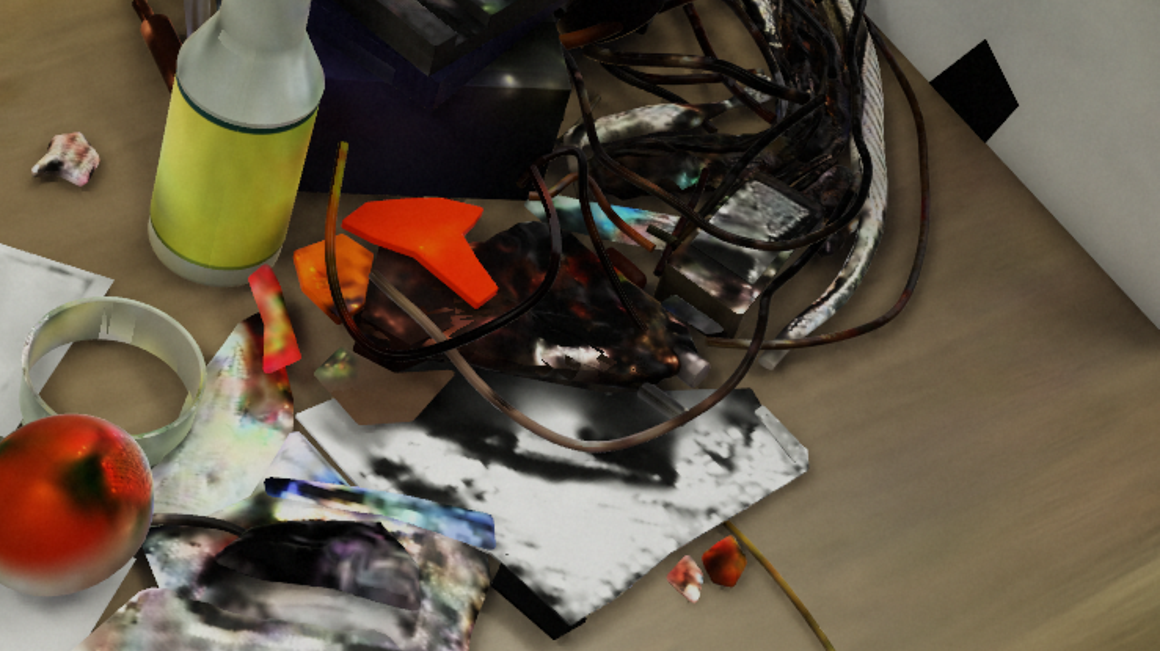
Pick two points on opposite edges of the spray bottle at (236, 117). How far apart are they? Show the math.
Physical size ≈ 6.7 cm
Edge pixels: (169, 105), (312, 131)
Size in pixels = √((312 - 169)² + (131 - 105)²) = 145 px
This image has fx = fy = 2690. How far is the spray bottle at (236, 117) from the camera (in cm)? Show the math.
Distance from the camera = focal length · physical size / size in pixels = 2690 · 6.7 / 145 = 124.3 cm
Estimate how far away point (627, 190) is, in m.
1.39
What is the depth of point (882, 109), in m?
1.47
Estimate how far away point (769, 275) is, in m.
1.34
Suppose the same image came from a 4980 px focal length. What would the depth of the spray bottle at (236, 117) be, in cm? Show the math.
Distance from the camera = focal length · physical size / size in pixels = 4980 · 6.7 / 145 = 230.1 cm
